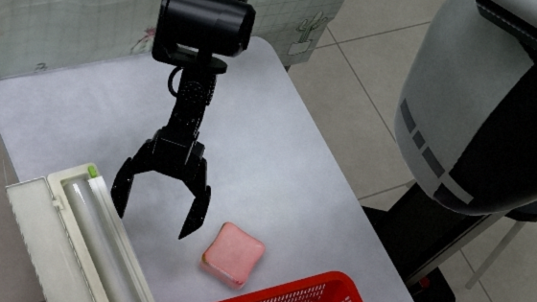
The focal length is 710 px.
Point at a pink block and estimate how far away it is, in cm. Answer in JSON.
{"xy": [232, 244], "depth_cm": 125.5}
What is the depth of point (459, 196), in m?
1.025
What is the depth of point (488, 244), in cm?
232.2
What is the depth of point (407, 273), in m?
1.581
